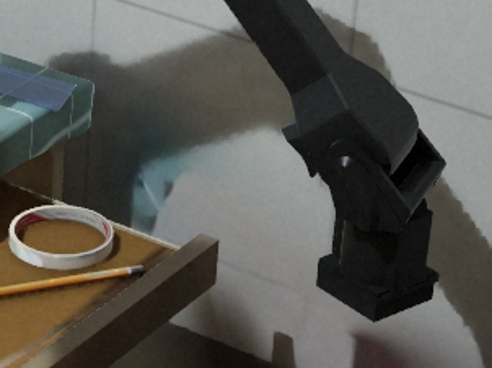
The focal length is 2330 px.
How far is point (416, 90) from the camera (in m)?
1.856
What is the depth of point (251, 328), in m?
2.056
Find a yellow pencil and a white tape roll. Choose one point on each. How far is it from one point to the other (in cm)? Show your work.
Yellow pencil: at (26, 290), depth ≈ 185.7 cm
White tape roll: at (38, 212), depth ≈ 195.6 cm
Offset across the image ≈ 6.2 cm
Depth offset = 195.6 − 185.7 = 9.9 cm
Distance = √(offset across the image² + depth offset²) = √(6.2² + 9.9²) = 11.7 cm
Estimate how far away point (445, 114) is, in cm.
184.8
